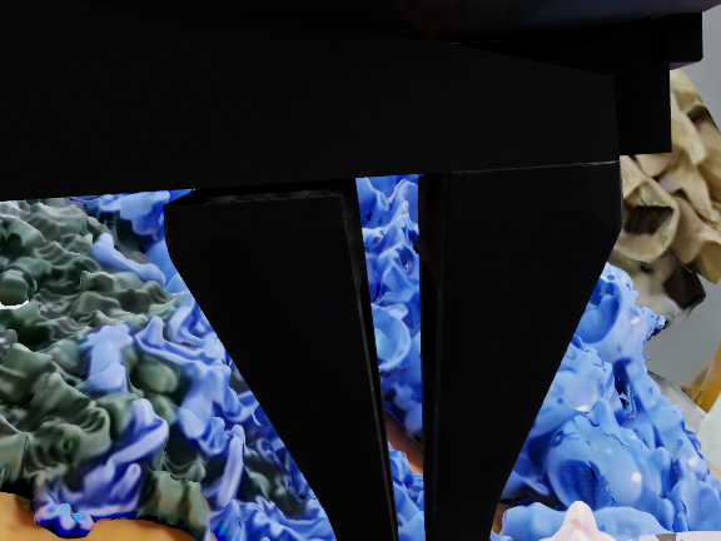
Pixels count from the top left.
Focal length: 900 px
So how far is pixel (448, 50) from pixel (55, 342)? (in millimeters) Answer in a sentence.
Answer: The straight-line distance between pixel (448, 50) and pixel (55, 342) is 307 millimeters.
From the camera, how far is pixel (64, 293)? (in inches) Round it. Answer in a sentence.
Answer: From the lens, pixel (64, 293) is about 17 inches away.
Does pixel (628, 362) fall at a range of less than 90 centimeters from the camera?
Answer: Yes.
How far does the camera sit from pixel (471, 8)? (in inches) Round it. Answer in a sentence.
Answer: Seen from the camera, pixel (471, 8) lies at a depth of 5 inches.
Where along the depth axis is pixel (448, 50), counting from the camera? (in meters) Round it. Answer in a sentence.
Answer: The z-distance from the camera to pixel (448, 50) is 0.10 meters.
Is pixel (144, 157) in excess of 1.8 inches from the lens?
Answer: Yes.
